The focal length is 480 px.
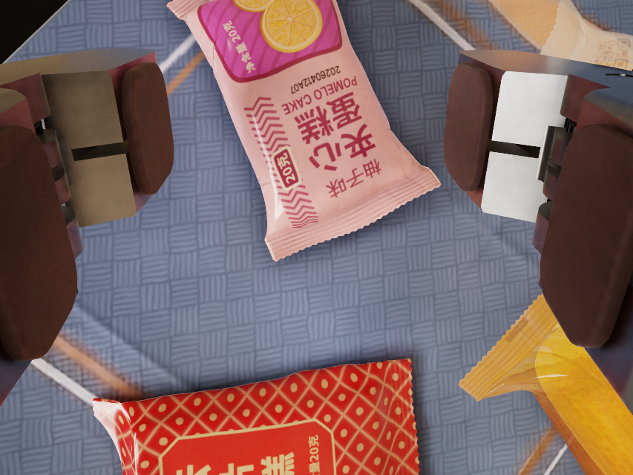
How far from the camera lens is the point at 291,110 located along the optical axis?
0.540ft

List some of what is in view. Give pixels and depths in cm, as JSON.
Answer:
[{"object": "pink cake pack", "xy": [272, 71], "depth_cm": 16.4}]

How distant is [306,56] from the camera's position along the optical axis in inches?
6.46

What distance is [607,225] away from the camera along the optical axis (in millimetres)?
60

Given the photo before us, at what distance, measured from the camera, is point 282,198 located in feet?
0.551

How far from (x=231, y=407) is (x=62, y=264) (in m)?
0.115

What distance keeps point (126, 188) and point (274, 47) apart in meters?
0.080

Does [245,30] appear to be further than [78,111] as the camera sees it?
Yes

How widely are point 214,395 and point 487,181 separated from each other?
0.123m

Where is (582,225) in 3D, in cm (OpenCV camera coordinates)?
(3.8, -0.2, 6.7)

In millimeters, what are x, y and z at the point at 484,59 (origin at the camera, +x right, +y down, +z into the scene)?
(43, -45, 122)

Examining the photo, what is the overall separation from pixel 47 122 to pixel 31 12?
2.372 feet

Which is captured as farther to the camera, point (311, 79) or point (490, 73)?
point (311, 79)

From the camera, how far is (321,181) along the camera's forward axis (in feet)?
0.544

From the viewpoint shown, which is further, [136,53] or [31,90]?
[136,53]

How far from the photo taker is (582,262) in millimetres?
67

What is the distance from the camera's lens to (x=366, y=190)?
0.172 meters

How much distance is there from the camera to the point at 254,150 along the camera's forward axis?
170mm
